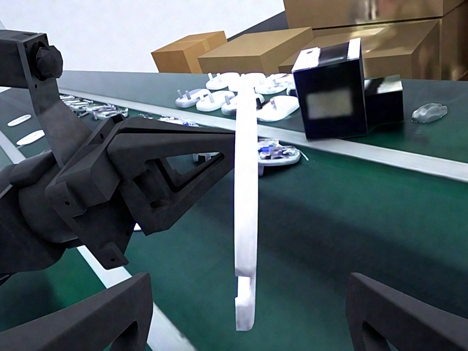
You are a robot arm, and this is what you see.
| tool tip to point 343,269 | 358 millimetres. |
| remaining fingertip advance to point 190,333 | 248 millimetres. |
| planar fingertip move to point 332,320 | Right 96 millimetres / down 204 millimetres. |
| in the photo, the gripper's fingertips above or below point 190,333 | Above. |
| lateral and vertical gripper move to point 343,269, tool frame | Right 123 millimetres / down 180 millimetres. |
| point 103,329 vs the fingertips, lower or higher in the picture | Lower. |
